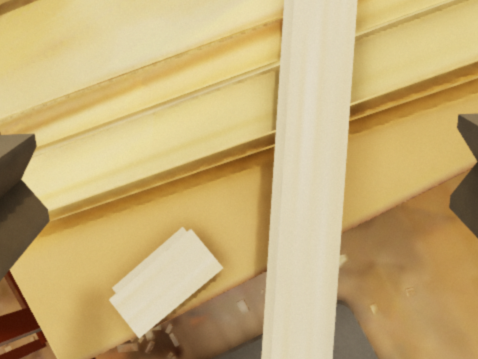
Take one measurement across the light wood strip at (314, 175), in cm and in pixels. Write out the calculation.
Physical size: about 2.4 cm
Opposite edges: (273, 173), (344, 177)
Size in the image = sqrt((344 - 273)^2 + (177 - 173)^2) = 71 px
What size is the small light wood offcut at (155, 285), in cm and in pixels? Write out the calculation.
Physical size: about 4.8 cm
Opposite edges: (121, 315), (204, 245)
Size in the image = sqrt((204 - 121)^2 + (315 - 245)^2) = 109 px
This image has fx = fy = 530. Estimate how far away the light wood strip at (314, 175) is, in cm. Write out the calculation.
Depth = focal length * physical size / size in the image = 530 * 2.4 / 71 = 17.9 cm
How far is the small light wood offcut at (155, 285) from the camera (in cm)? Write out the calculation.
Depth = focal length * physical size / size in the image = 530 * 4.8 / 109 = 23.3 cm
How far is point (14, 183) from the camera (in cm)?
10.6
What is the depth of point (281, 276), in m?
0.181
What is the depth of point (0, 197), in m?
0.100
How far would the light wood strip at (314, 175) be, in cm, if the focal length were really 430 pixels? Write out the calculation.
Depth = focal length * physical size / size in the image = 430 * 2.4 / 71 = 14.5 cm
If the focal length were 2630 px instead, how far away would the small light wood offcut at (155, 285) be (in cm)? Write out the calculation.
Depth = focal length * physical size / size in the image = 2630 * 4.8 / 109 = 115.8 cm
